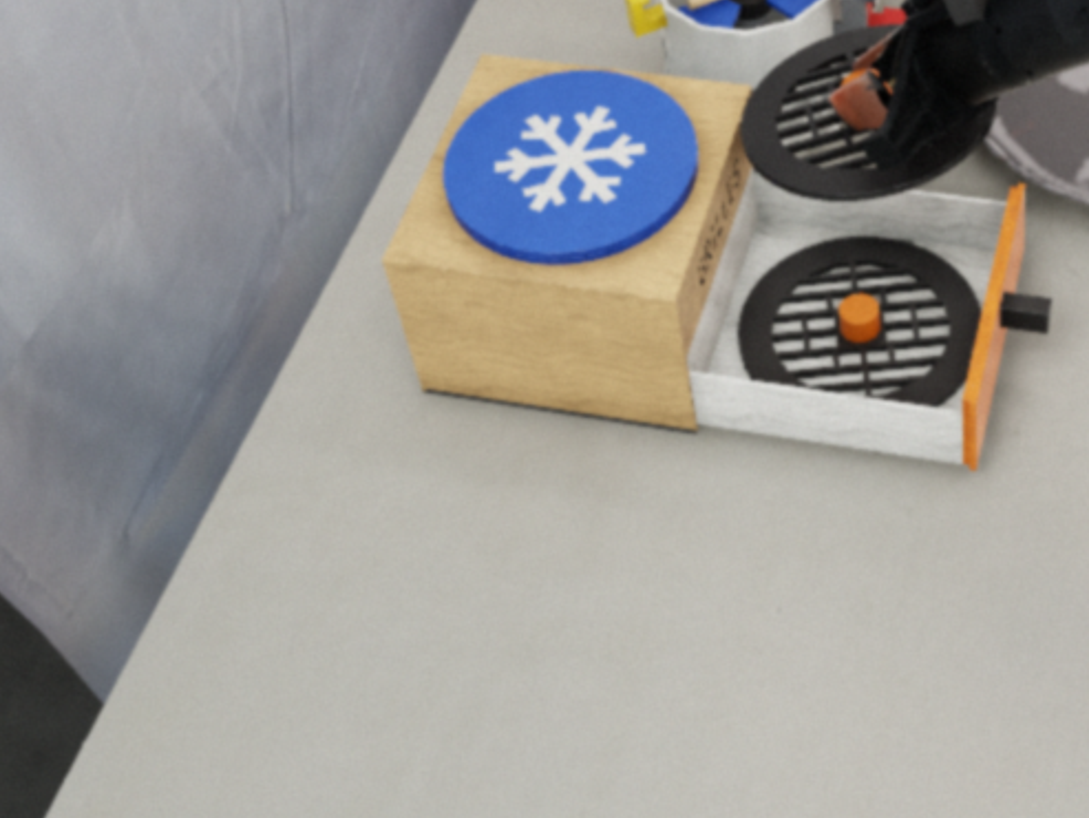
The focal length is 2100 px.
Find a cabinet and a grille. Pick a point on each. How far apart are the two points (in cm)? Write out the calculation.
Cabinet: pixel (679, 363), depth ≈ 120.0 cm
Grille: pixel (935, 273), depth ≈ 130.2 cm
Offset in the image plane ≈ 16.1 cm
Depth offset = 130.2 - 120.0 = 10.2 cm
Distance = √(offset in the image plane² + depth offset²) = √(16.1² + 10.2²) = 19.1 cm
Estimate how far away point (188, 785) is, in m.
1.113
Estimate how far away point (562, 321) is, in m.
1.197
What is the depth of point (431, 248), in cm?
119.8
